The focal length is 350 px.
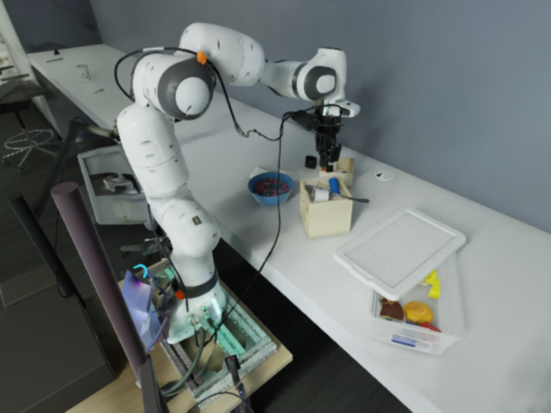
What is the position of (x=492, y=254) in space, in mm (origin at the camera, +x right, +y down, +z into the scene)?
(669, 147, 1071)

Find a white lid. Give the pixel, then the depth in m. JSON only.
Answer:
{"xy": [387, 268], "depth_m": 0.882}

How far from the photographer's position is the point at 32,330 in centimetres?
95.3

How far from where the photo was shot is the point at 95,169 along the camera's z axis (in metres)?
1.739

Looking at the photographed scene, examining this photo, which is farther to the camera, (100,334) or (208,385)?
(100,334)

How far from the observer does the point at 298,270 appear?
1.051 meters

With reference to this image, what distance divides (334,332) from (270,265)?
0.273 m

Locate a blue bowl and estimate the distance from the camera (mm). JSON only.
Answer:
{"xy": [252, 181], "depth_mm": 1361}

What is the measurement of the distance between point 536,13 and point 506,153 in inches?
15.89

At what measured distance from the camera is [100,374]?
0.879 m

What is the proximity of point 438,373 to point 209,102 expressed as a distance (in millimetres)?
767

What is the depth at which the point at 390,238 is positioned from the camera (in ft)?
3.183

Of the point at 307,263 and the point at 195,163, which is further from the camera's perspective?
the point at 195,163

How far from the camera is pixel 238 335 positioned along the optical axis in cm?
102.4

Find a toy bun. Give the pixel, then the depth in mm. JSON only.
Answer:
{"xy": [414, 309], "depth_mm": 894}

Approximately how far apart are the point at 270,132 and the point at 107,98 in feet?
4.342

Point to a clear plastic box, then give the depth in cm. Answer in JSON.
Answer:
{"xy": [410, 334], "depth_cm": 78.5}

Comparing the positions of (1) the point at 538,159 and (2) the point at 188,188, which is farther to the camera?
(1) the point at 538,159

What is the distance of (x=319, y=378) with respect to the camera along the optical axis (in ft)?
6.066

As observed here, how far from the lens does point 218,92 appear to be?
7.931 ft

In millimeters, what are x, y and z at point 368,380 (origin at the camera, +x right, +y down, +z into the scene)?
(486, 916, 1827)
